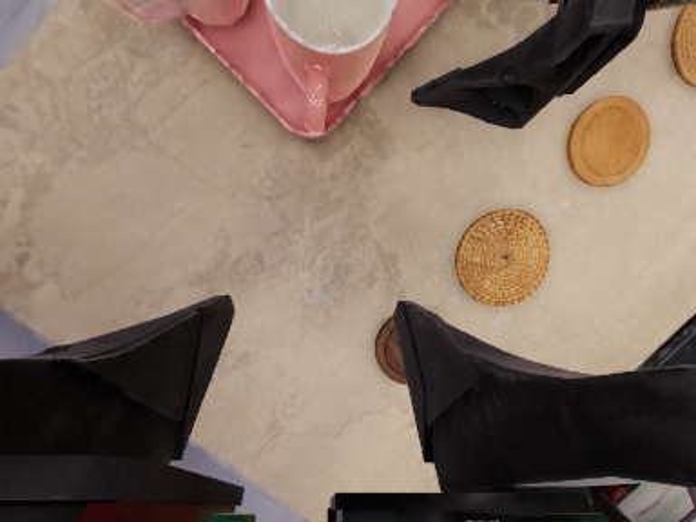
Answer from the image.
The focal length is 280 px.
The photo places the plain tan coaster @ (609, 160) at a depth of twelve inches.
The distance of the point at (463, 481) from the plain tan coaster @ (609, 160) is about fifteen inches.
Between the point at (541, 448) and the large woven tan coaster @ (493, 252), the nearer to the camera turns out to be the point at (541, 448).
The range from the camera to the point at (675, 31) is eleven inches.
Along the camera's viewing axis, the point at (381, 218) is twelve inches out.
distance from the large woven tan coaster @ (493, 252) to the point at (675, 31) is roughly eleven inches
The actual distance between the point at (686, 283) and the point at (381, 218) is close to fifteen inches.
